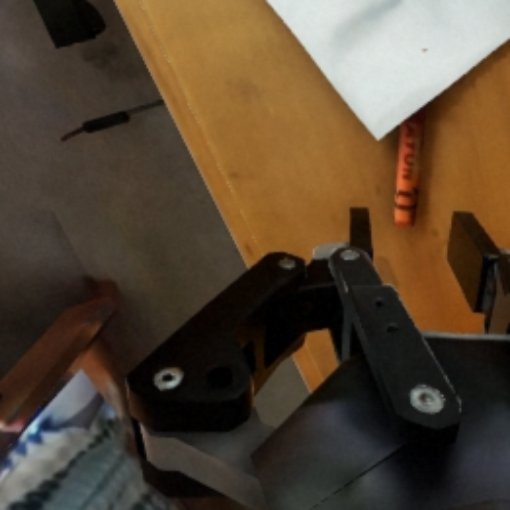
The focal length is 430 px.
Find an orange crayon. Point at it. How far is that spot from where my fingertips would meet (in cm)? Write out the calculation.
Where the fingertips would meet: pixel (408, 232), depth ~ 17.2 cm
Orange crayon: pixel (409, 202), depth ~ 18.6 cm
Ahead = object depth - fingertip depth = 18.6 - 17.2 = 1.4 cm
Right of the fingertips ~ 0.4 cm
Down from the fingertips ~ -1.2 cm
Distance = sqrt(ahead**2 + right**2 + down**2) = sqrt(1.4**2 + 0.4**2 + (-1.2)**2) = 1.9 cm
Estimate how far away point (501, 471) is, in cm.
6.9
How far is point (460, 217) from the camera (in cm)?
15.9
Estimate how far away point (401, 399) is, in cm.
7.3
